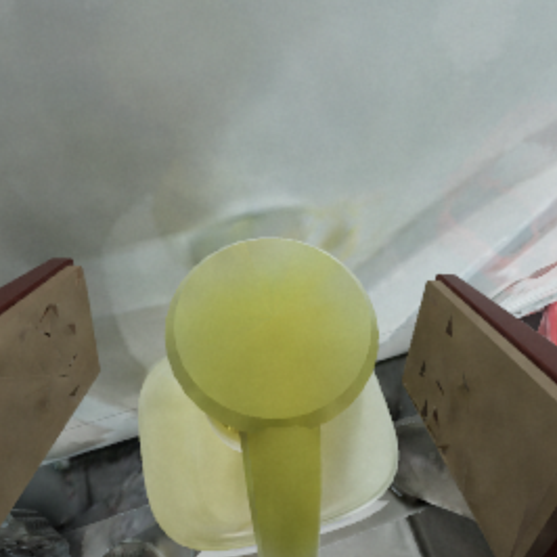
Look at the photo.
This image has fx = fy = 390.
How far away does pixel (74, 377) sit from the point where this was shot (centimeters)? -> ~6.3 centimeters
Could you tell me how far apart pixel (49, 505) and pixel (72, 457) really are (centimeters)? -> ~3.8 centimeters
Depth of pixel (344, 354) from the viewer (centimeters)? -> ~6.0 centimeters
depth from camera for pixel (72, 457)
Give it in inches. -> ~11.9 inches
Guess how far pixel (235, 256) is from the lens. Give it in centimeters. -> ~6.9 centimeters
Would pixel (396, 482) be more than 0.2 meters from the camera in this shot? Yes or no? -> yes
